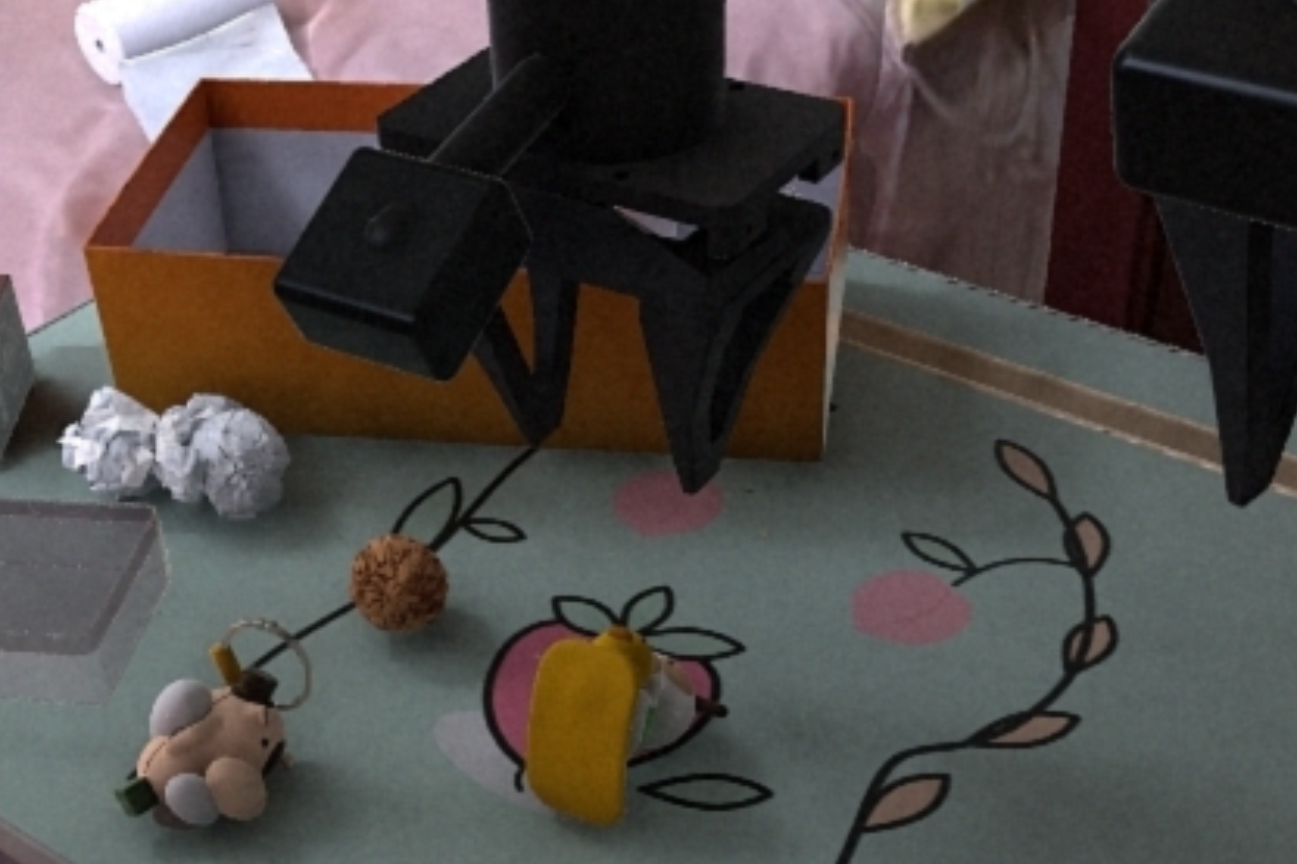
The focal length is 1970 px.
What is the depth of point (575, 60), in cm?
45.0
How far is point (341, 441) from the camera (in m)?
0.68
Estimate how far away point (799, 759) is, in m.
0.55
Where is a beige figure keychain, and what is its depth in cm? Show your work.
Position in the image: (197, 768)
Opposite edges: (180, 829), (273, 621)
Size in the image = √((273 − 180)² + (829 − 621)²) = 228 px
Actual size ≈ 6.1 cm
Depth = focal length × actual size / size in the image = 1970 × 6.1 / 228 = 52.7 cm
